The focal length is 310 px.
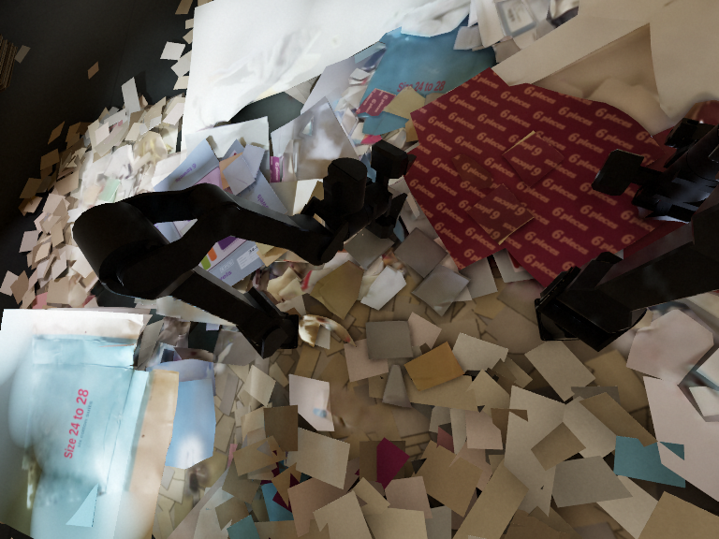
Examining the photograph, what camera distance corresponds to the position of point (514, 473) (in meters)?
0.500

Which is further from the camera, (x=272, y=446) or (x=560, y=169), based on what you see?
(x=272, y=446)

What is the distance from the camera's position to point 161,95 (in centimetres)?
114.0

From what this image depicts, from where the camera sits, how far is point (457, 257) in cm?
56.5

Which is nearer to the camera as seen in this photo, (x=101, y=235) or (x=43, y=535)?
(x=101, y=235)

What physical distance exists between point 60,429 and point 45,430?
0.133 ft

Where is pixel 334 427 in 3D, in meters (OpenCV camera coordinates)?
(-0.048, 0.306, 0.597)

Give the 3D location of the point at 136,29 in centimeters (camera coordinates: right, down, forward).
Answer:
(-94.8, -101.9, 130.7)

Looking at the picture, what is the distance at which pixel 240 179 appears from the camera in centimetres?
79.4

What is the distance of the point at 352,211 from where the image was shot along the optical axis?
1.527 feet

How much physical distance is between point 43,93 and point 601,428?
7.492 ft

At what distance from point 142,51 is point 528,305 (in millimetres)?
1667

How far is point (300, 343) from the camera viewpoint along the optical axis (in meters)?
0.672

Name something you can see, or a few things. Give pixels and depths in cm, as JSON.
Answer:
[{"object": "teal blue printed sheet", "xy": [432, 73], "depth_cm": 78.4}, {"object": "dark red printed sheet", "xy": [586, 141], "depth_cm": 54.4}]

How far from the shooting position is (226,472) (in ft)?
2.119

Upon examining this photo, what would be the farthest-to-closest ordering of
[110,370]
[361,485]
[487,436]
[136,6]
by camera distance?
[136,6]
[110,370]
[361,485]
[487,436]

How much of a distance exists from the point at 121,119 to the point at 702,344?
1671 mm

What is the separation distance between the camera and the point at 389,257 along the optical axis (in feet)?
2.134
